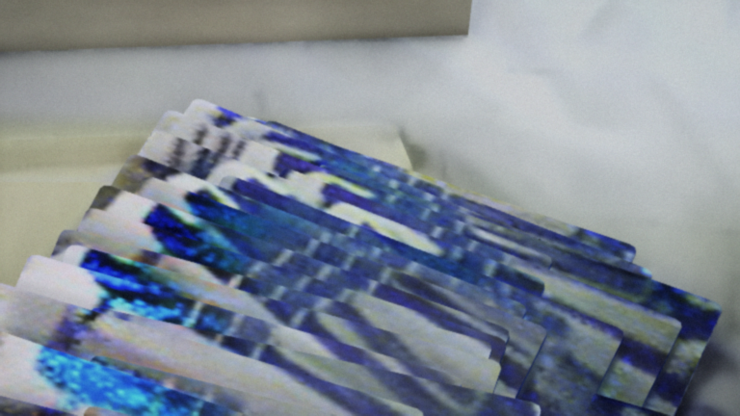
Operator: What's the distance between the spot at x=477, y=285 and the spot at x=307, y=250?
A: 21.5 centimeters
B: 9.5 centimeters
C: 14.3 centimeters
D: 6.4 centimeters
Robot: D
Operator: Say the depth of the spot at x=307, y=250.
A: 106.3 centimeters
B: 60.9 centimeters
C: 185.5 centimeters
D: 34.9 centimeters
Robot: A
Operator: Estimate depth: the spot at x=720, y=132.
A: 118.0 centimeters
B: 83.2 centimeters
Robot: A
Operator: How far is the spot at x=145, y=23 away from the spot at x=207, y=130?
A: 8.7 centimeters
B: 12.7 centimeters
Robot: A
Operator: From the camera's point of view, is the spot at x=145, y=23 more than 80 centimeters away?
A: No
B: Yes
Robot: B
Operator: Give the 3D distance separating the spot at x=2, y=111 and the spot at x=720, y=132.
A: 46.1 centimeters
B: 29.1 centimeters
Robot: B
